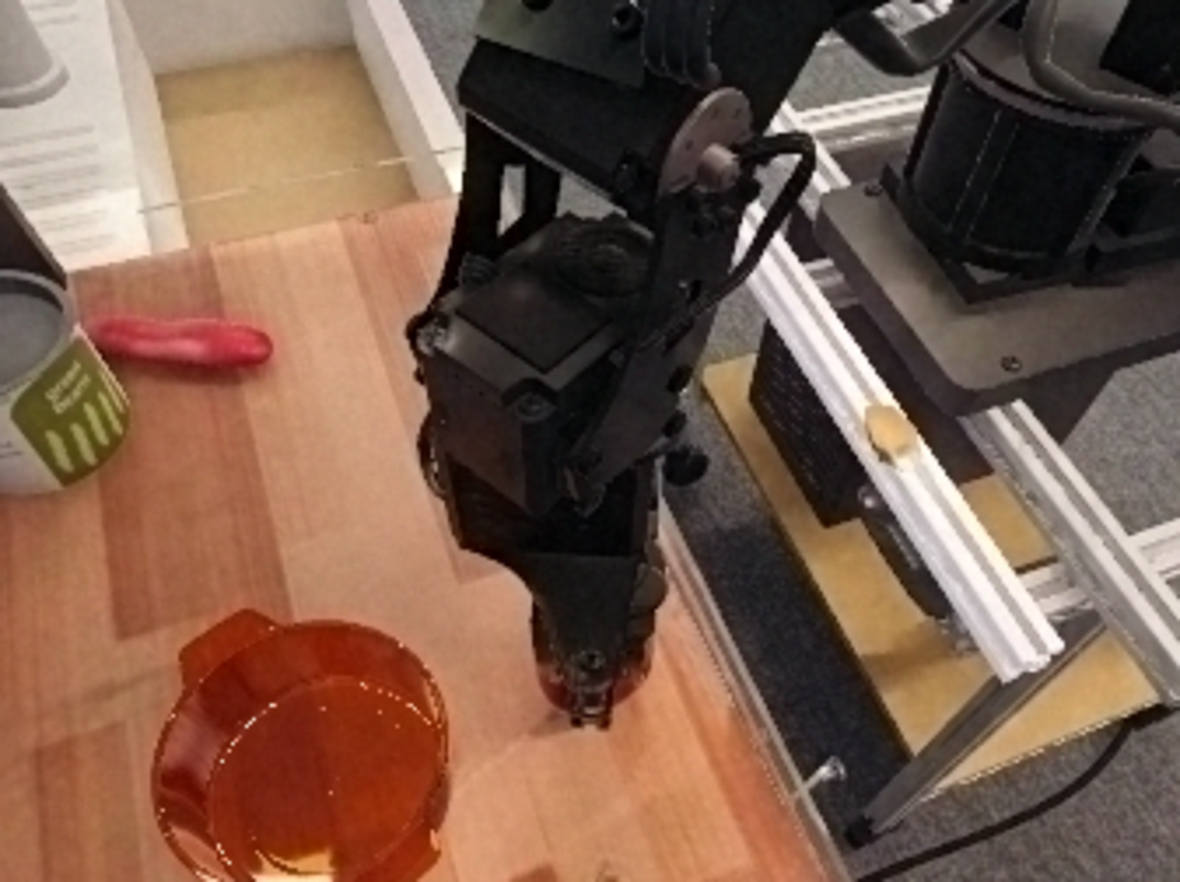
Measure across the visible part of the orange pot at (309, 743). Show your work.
True span: about 8.6 cm
Edge pixels: (161, 738), (451, 792)
Apparent span = sqrt((451 - 161)^2 + (792 - 738)^2) = 295 px
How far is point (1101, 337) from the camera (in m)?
0.401
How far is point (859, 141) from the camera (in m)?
0.557
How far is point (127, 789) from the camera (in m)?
0.295
